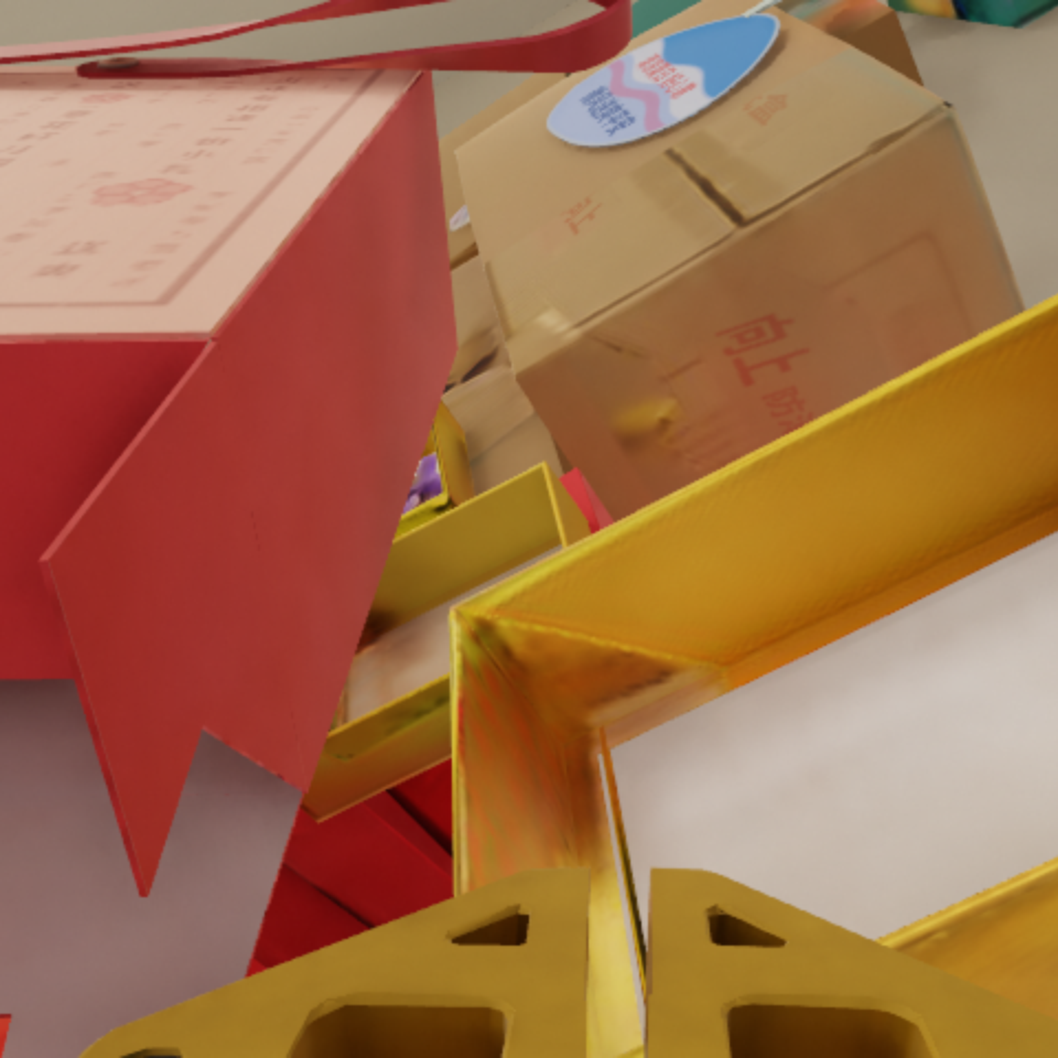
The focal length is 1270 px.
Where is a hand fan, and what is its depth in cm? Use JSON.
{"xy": [717, 51], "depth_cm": 102.5}
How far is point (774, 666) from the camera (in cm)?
28.3
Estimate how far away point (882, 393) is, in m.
0.26
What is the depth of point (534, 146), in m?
1.09
